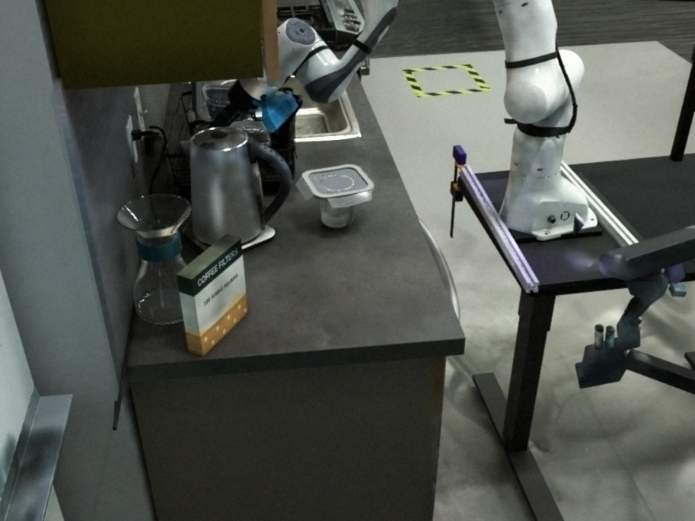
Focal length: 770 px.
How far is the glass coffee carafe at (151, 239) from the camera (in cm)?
144.8
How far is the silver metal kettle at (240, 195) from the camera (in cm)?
161.9
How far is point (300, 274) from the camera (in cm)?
156.5
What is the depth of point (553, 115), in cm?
168.4
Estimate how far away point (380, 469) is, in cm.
156.1
